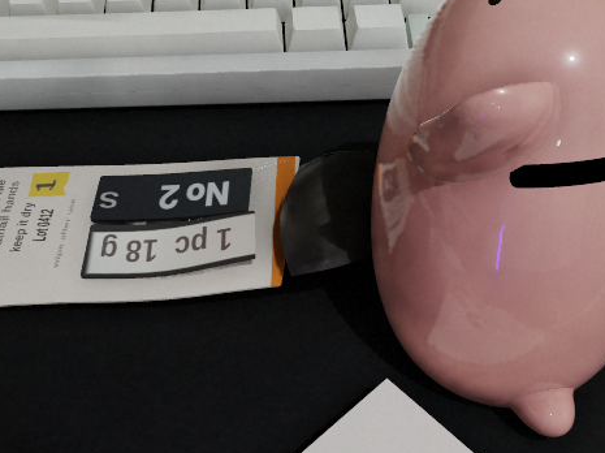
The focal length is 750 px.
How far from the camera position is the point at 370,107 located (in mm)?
299

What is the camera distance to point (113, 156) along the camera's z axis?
0.278m

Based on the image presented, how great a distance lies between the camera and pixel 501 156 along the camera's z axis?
0.163 meters

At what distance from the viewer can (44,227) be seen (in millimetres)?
247

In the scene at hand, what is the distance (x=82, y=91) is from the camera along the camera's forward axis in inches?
11.22

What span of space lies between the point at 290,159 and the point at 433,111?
9.5 cm

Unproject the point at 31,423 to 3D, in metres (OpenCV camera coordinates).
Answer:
(-0.077, 0.056, 0.206)

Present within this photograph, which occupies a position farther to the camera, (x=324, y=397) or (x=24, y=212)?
(x=24, y=212)

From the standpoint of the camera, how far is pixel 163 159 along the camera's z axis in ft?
0.912

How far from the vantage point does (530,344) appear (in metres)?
0.185

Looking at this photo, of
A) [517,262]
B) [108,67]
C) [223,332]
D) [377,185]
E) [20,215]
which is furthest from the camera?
[108,67]

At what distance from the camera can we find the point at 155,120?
0.292m

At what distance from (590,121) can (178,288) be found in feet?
0.412

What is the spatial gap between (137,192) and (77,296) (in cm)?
4.3

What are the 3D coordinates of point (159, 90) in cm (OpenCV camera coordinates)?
(-5.5, -5.2, 28.7)

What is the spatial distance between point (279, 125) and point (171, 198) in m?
0.062

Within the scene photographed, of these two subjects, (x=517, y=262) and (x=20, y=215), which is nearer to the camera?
(x=517, y=262)
